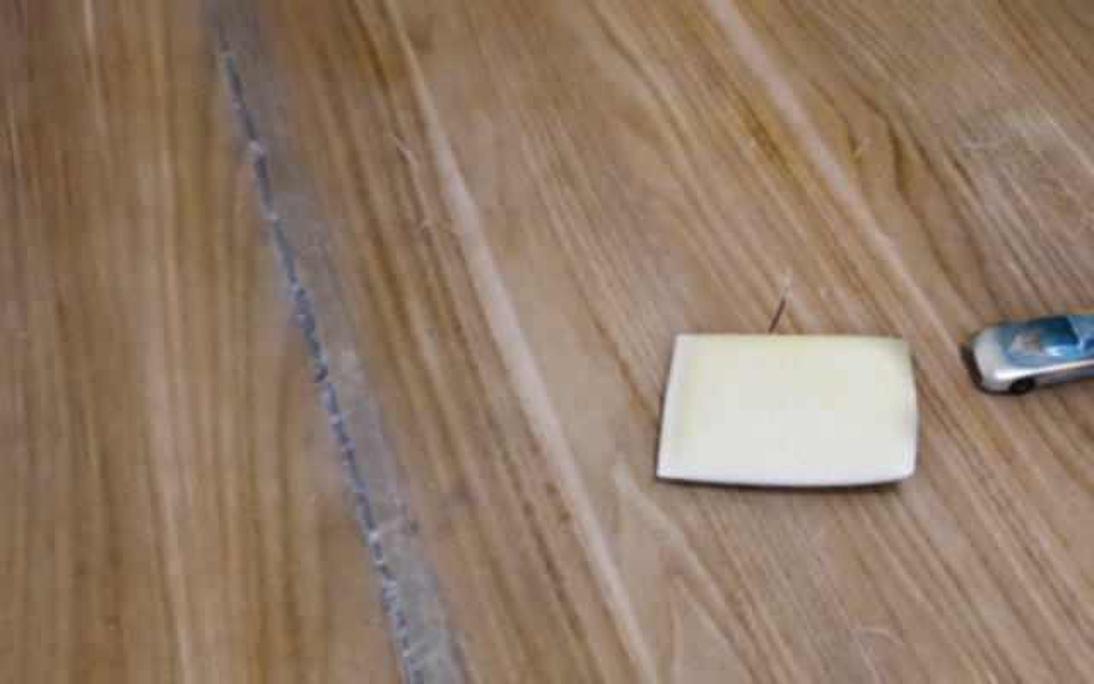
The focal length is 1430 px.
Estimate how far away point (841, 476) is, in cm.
57.5
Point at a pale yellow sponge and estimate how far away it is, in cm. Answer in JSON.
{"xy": [804, 433], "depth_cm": 58.7}
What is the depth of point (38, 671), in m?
0.588
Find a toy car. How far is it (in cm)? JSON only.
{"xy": [995, 363], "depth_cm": 60.0}
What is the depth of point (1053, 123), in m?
0.700
